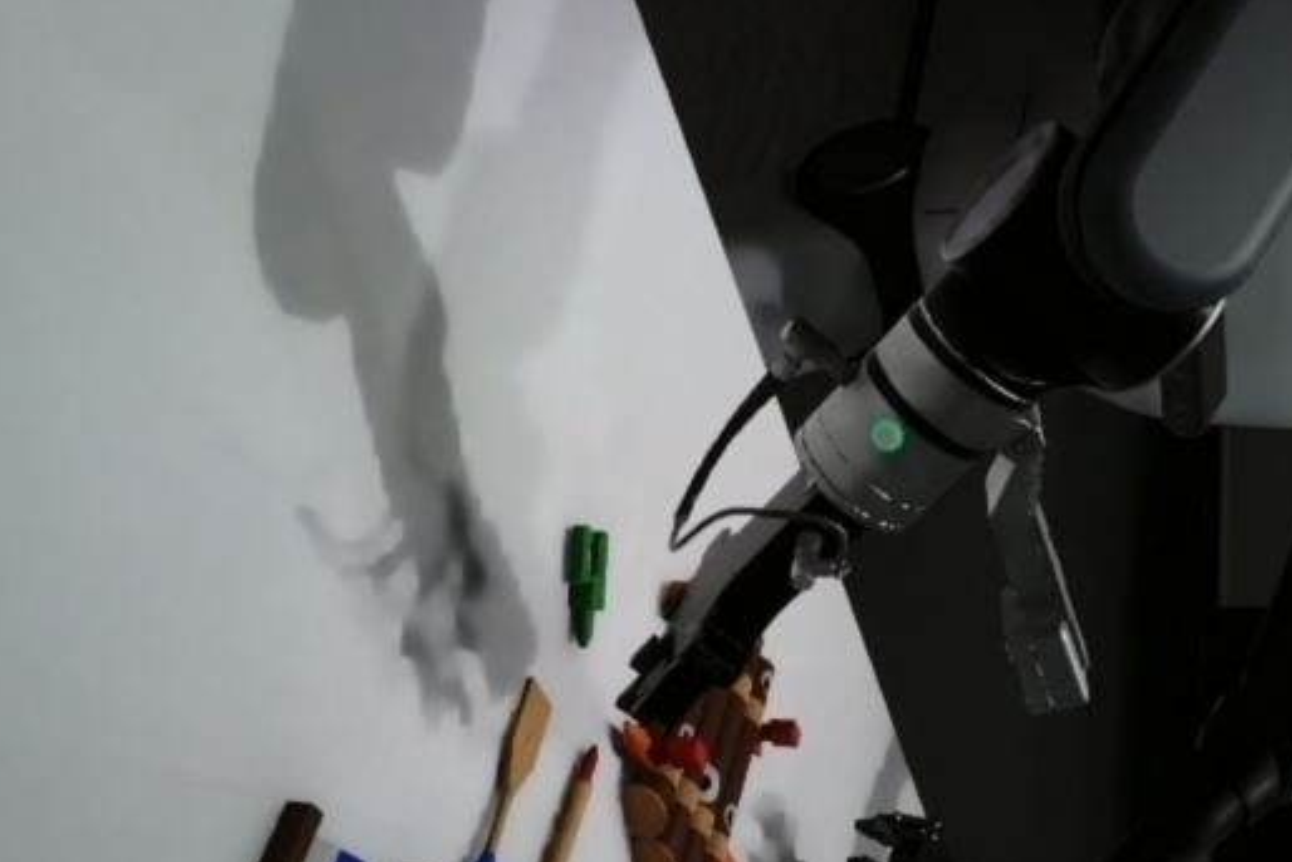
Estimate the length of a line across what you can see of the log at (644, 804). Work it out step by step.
Physical size ≈ 4.2 cm
Endpoints: (635, 833), (657, 764)
Size in pixels = √((657 - 635)² + (833 - 764)²) = 72 px
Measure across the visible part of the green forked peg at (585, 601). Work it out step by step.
Physical size ≈ 6.2 cm
Endpoints: (583, 648), (590, 530)
Size in pixels = √((590 - 583)² + (648 - 530)²) = 118 px
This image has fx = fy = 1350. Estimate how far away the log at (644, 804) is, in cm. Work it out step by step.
Distance from the camera = focal length · physical size / size in pixels = 1350 · 4.2 / 72 = 78.8 cm
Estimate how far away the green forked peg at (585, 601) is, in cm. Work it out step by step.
Distance from the camera = focal length · physical size / size in pixels = 1350 · 6.2 / 118 = 70.9 cm
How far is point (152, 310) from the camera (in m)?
0.46
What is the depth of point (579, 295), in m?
0.74
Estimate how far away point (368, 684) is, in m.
0.56
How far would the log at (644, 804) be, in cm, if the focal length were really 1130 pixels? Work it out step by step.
Distance from the camera = focal length · physical size / size in pixels = 1130 · 4.2 / 72 = 65.9 cm
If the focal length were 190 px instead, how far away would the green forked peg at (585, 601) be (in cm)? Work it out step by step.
Distance from the camera = focal length · physical size / size in pixels = 190 · 6.2 / 118 = 10.0 cm
